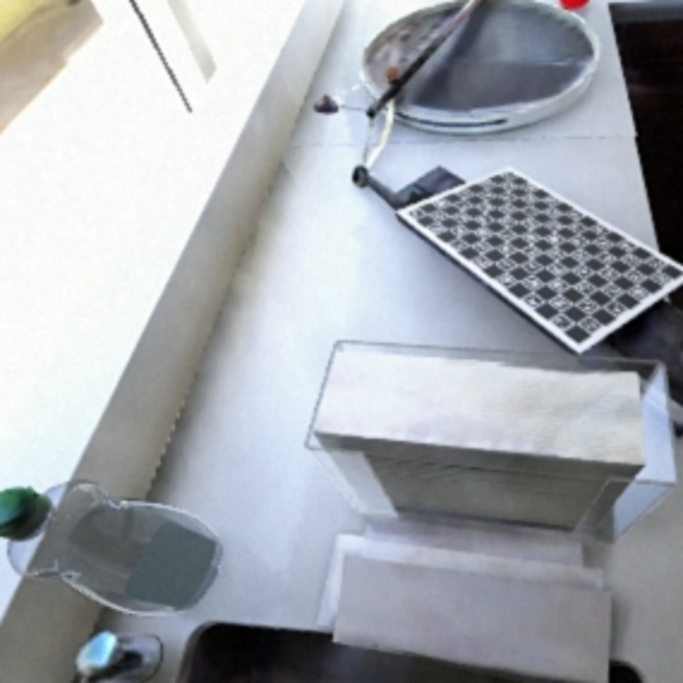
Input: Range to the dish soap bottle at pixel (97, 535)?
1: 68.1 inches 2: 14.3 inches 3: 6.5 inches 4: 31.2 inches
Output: 2
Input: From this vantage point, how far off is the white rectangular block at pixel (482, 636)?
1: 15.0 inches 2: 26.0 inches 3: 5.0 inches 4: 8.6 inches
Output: 1
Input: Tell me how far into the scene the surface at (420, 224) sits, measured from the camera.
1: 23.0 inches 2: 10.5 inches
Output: 1
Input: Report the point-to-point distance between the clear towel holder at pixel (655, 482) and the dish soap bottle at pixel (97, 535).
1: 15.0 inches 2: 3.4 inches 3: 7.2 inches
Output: 1
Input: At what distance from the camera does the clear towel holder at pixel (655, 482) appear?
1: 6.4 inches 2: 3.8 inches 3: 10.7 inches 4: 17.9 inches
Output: 3
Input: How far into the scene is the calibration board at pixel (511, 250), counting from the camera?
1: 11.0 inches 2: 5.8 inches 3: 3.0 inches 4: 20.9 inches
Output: 4
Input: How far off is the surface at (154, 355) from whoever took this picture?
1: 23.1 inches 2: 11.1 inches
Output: 1
